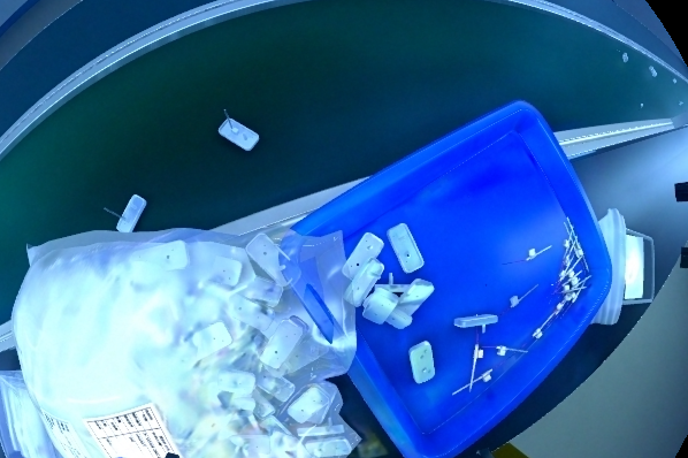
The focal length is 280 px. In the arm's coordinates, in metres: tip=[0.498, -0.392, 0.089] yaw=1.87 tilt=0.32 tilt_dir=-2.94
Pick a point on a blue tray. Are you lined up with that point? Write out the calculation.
Blue tray: at (526, 172)
Where the gripper would land: (319, 364)
Gap right in the picture ≈ 0.239 m
Gap up in the picture ≈ 0.183 m
Picture right, in the arm's axes = (cos(yaw), sin(yaw)) = (cos(1.87), sin(1.87)) = (-0.295, 0.956)
Picture up, in the arm's axes = (-sin(yaw), cos(yaw)) = (-0.956, -0.295)
Move = gap right × picture right + gap up × picture up = 0.239 × (-0.295, 0.956) + 0.183 × (-0.956, -0.295) = (-0.245, 0.174) m
Target = tip + move = (0.498, -0.392) + (-0.245, 0.174) = (0.253, -0.218) m
Length of the move = √((-0.245)² + 0.174²) = 0.301 m
Lined up (within 0.02 m)? 0.301 ≥ 0.02, so no
